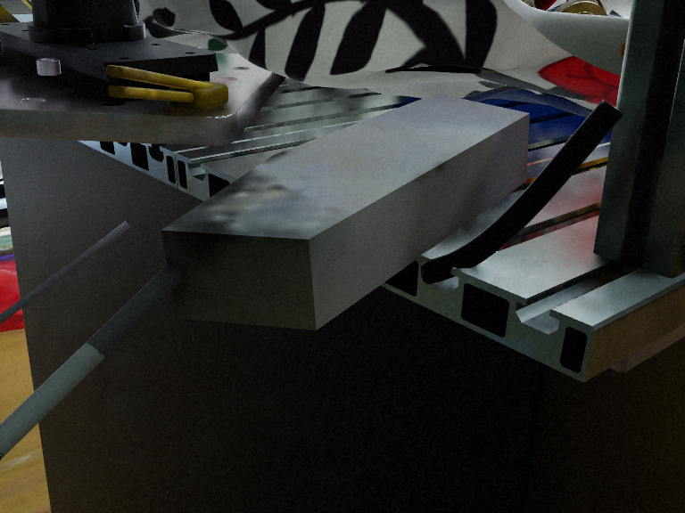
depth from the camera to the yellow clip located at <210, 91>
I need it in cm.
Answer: 40.6
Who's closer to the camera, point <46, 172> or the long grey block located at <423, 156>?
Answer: long grey block located at <423, 156>
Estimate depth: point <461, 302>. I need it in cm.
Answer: 26.4
